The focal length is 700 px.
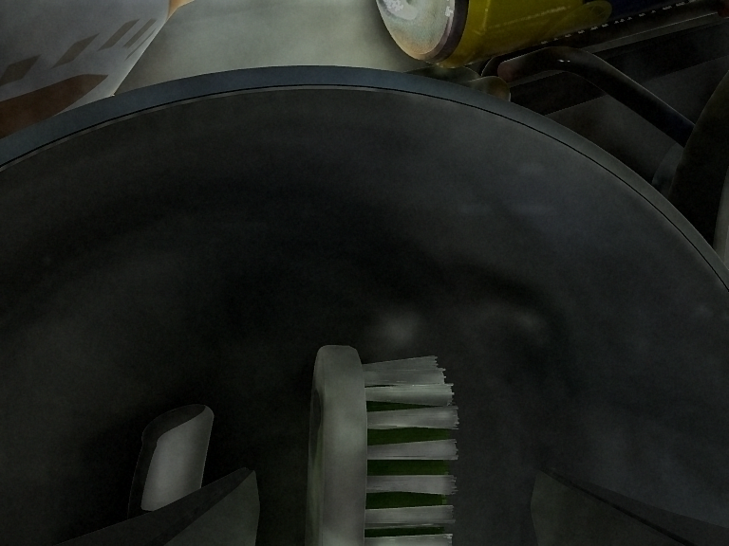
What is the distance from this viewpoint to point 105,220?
0.477 ft

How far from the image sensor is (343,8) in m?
0.220

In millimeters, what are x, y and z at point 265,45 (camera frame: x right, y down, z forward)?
(-30, -69, 211)

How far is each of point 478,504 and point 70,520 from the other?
0.332 ft

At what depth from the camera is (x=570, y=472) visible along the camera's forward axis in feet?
0.575

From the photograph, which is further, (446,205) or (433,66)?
(433,66)

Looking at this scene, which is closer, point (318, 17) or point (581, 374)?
point (581, 374)

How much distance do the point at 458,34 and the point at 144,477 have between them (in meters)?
0.135

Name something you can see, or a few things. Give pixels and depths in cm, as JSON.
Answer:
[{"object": "scrub brush", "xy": [395, 420], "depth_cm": 14.3}]

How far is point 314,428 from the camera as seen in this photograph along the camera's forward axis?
0.513ft

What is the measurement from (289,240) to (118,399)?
0.053 m

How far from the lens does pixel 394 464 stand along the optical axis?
146 millimetres

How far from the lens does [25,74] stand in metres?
0.108

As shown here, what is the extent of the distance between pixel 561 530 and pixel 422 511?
0.118 feet

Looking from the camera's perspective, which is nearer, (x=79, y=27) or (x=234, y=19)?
(x=79, y=27)

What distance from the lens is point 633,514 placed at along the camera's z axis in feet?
0.291

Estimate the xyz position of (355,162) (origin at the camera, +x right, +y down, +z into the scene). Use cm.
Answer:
(-0.2, -2.1, 13.2)

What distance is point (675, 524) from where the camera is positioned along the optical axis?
8.3 centimetres
